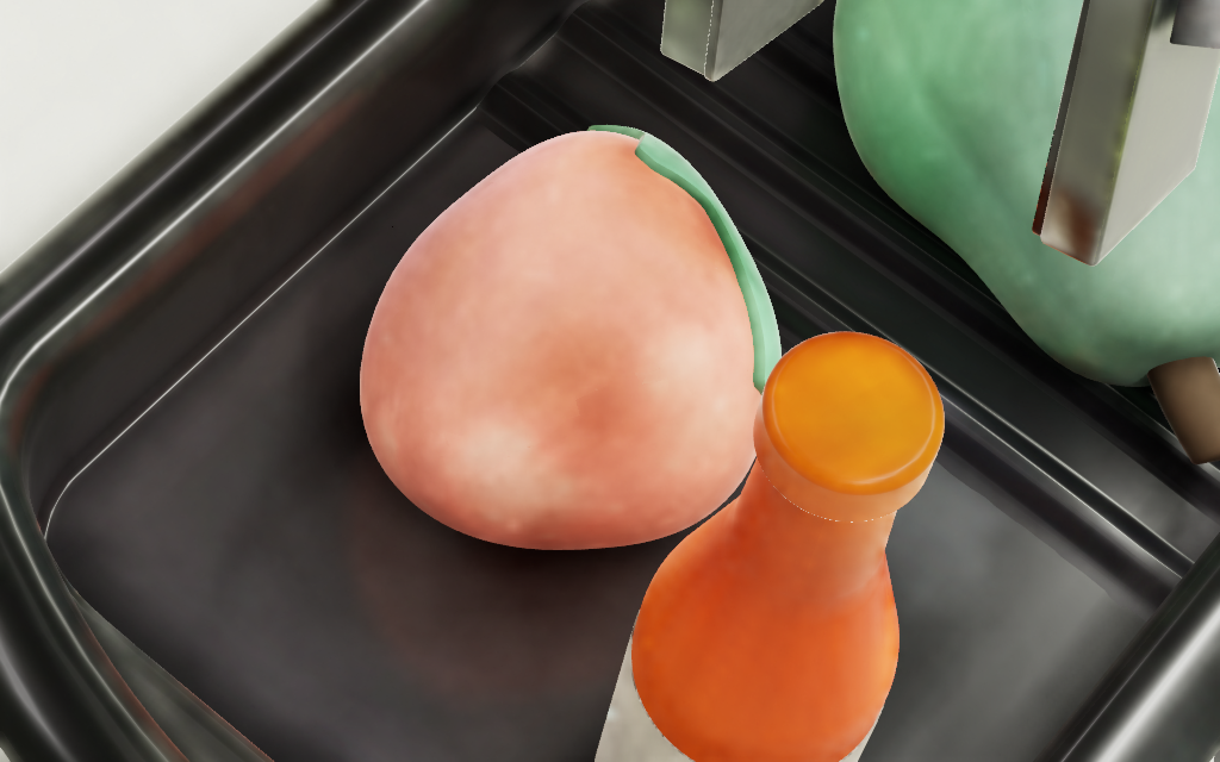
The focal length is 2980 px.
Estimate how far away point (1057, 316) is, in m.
0.40
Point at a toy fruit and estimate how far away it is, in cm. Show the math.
Pixel: (637, 292)
Edges: (392, 482), (745, 246)
Apparent size = √((745 − 392)² + (482 − 246)²) = 425 px
True size ≈ 5.3 cm
Depth = focal length × true size ÷ apparent size = 2980 × 5.3 ÷ 425 = 37.2 cm
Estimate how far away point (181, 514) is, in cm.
39.2
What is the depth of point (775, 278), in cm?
41.8
